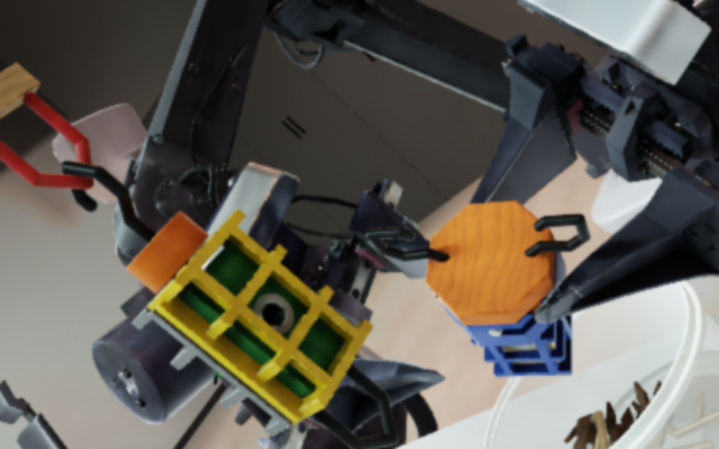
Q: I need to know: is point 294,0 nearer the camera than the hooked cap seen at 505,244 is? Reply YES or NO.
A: NO.
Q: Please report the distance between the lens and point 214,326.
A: About 263 millimeters.
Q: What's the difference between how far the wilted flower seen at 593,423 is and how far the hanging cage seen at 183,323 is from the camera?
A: About 217 millimeters.
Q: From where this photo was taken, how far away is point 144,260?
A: About 269 millimeters.
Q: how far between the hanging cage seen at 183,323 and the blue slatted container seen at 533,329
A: About 144 millimeters.
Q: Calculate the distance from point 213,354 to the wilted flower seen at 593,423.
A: About 298 millimeters.
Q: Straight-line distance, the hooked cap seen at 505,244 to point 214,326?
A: About 124 millimeters.
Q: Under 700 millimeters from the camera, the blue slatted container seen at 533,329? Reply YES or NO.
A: YES.
